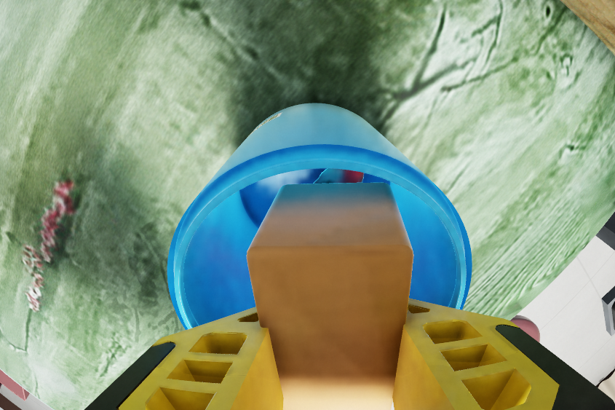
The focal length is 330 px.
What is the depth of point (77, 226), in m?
0.207
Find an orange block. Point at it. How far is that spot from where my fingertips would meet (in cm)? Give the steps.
Where the fingertips would meet: at (333, 314), depth ≈ 9.6 cm
Orange block: at (335, 330), depth ≈ 7.3 cm
Ahead = object depth - fingertip depth = 7.3 - 9.6 = -2.3 cm
Right of the fingertips ≈ -0.1 cm
Down from the fingertips ≈ -0.3 cm
Distance = √(ahead² + right² + down²) = √((-2.3)² + (-0.1)² + (-0.3)²) = 2.3 cm
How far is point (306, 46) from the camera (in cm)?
16.7
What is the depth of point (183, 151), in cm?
18.9
